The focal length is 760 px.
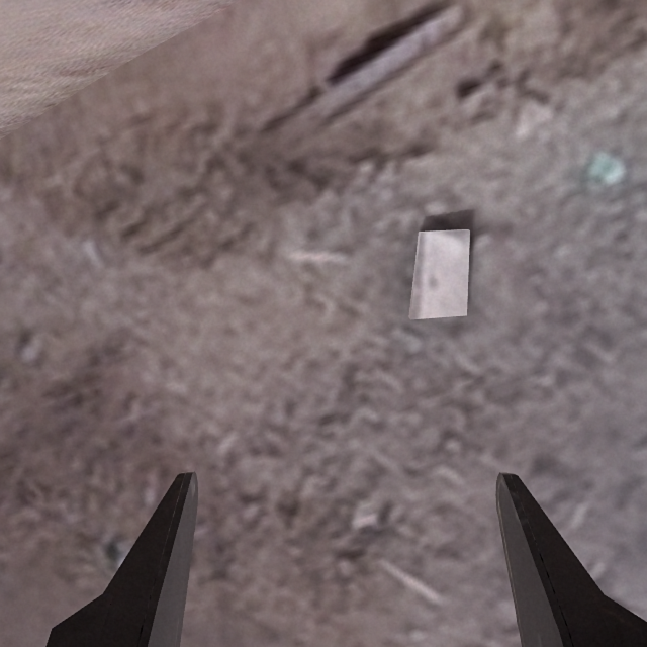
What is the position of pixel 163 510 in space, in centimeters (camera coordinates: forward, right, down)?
(11.5, -2.4, 2.8)

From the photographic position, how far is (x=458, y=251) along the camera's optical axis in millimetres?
216

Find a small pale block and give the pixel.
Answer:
[429,297]

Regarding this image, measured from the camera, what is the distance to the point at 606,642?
0.305ft

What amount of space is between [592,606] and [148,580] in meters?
0.058

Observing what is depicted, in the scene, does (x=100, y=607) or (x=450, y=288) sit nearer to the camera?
(x=100, y=607)

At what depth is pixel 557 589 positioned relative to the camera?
0.329ft

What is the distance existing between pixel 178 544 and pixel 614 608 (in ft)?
0.199

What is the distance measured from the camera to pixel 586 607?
0.320 ft

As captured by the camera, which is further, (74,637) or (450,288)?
(450,288)

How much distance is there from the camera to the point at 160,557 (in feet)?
0.347

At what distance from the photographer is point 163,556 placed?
106mm

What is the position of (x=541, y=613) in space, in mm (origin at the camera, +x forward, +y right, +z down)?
(102, 29, 39)

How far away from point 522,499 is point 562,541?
0.40 inches

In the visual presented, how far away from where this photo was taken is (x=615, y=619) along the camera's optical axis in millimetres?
96

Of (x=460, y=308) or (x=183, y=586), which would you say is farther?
(x=460, y=308)

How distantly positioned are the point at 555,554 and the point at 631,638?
0.62 inches

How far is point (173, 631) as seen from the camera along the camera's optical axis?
108 millimetres
